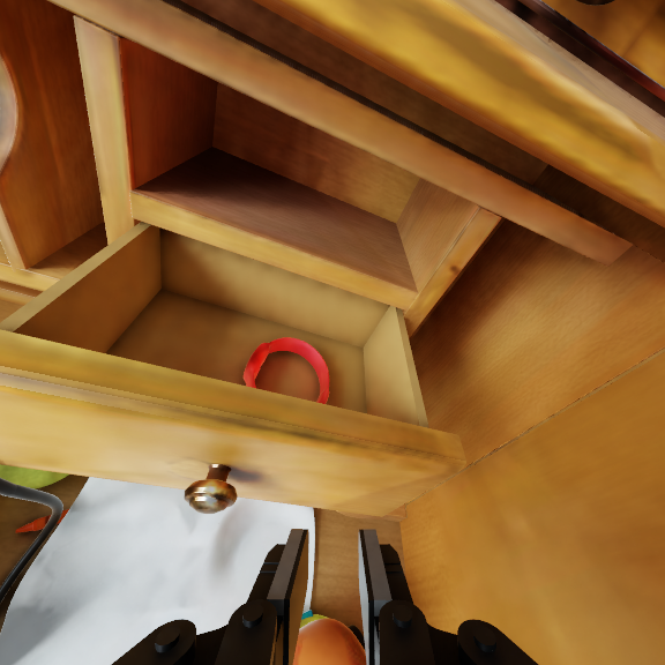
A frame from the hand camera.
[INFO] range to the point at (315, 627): 0.218 m.
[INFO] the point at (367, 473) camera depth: 0.136 m.
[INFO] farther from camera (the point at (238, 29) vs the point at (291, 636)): The point at (238, 29).
